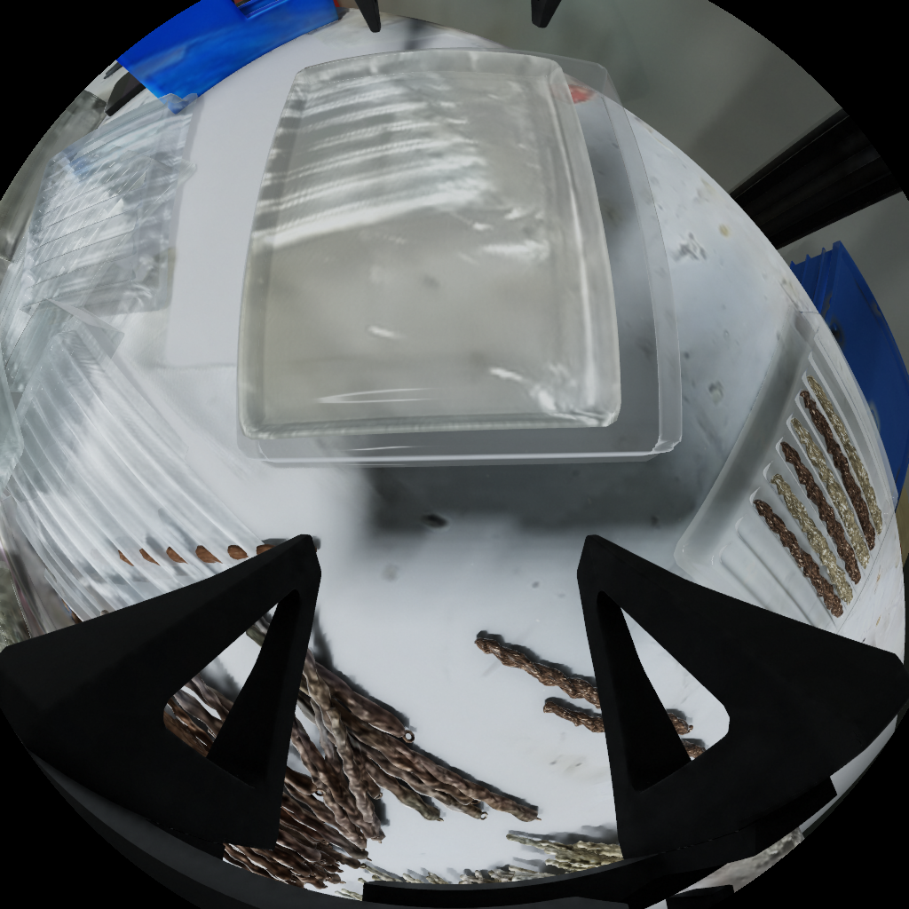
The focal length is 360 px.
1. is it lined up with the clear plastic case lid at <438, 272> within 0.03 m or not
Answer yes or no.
no
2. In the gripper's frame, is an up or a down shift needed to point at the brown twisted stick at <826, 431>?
up
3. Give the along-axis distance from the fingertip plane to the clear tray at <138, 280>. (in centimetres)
5.7 cm
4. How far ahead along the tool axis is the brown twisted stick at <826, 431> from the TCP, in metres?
0.035 m
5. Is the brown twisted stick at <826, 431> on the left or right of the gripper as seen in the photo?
right
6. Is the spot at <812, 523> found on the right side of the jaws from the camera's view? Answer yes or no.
yes
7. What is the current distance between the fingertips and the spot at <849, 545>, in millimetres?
239 mm
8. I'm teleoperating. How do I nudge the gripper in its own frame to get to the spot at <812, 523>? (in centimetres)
right: 18.2 cm, down: 1.9 cm, forward: 2.0 cm
